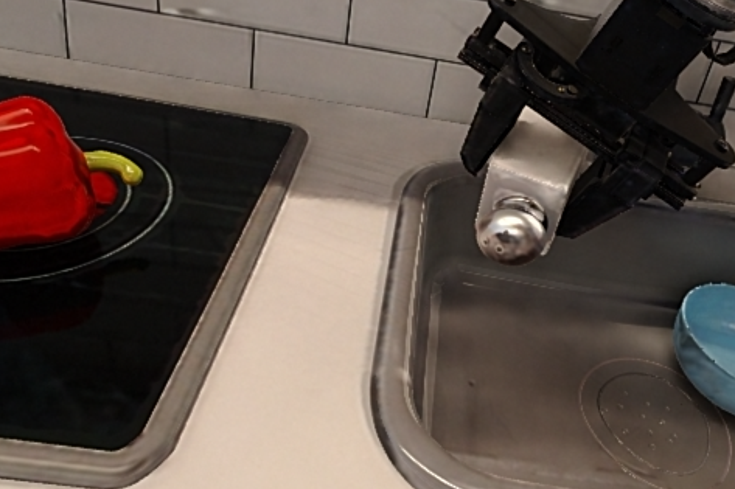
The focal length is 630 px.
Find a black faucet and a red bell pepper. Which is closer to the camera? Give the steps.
Black faucet: pixel (718, 112), depth: about 34.9 cm
Red bell pepper: pixel (30, 197), depth: about 20.9 cm
Depths: 20.9 < 34.9
Closer: red bell pepper
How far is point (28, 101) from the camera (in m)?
0.221
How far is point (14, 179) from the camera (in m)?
0.208
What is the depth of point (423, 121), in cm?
38.3
